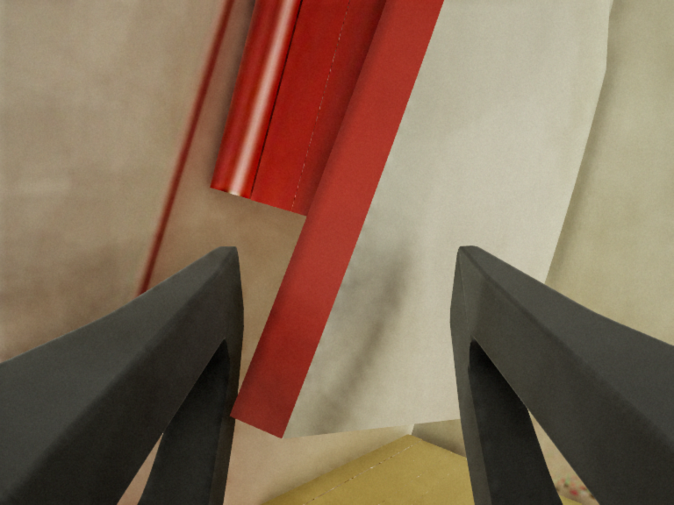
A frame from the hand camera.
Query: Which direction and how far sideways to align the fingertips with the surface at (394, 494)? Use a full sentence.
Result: Seen from the wrist camera, the surface at (394, 494) is offset from the fingertips by 1.8 cm to the right.
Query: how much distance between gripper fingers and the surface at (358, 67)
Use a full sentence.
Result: The surface at (358, 67) is located 3.8 cm from the end effector's fingertips.
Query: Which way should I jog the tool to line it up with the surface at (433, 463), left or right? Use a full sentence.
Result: The surface at (433, 463) lies to the gripper's right.
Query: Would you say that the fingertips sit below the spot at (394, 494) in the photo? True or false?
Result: False.
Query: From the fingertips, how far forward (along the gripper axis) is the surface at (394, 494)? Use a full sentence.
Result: The remaining forward travel before the fingers are even with the surface at (394, 494) is 5.8 cm.
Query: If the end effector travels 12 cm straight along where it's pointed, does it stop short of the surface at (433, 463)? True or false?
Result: False.
